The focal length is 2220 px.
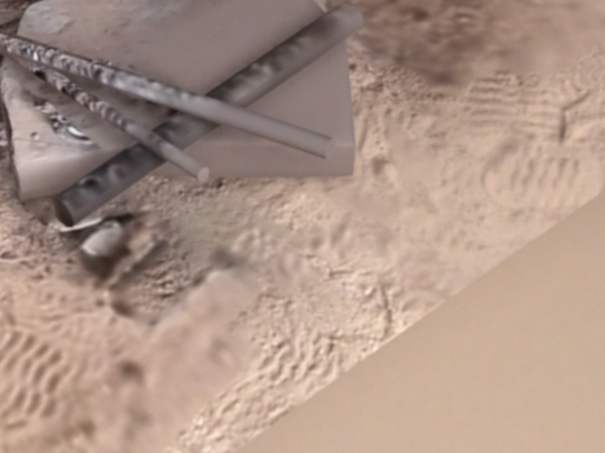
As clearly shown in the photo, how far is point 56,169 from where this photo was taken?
2.28 meters

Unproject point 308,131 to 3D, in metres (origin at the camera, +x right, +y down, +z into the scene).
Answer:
(0.005, -0.094, 2.200)

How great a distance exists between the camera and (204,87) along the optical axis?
234.5cm

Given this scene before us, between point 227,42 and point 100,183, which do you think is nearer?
point 100,183

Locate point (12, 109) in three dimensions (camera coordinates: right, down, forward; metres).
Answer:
(-0.302, -0.122, 2.313)

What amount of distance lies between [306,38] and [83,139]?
0.864 ft

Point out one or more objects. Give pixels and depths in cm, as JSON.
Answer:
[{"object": "long thin metal rod", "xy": [260, 123], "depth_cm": 221.4}, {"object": "thick metal bar", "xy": [342, 18], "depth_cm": 237.8}]

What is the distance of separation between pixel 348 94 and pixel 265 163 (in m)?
0.12

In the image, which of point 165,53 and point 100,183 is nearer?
point 100,183

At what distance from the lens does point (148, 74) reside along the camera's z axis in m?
2.35

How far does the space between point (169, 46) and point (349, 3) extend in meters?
0.20

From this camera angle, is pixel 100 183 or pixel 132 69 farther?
pixel 132 69

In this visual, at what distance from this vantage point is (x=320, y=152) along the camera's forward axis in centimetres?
219.0

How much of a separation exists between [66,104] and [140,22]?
146 millimetres

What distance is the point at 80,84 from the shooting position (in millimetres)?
2340

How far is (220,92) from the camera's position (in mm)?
2295

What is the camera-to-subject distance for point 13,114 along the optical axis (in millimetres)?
2307

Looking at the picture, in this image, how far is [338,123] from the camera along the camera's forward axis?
7.608ft
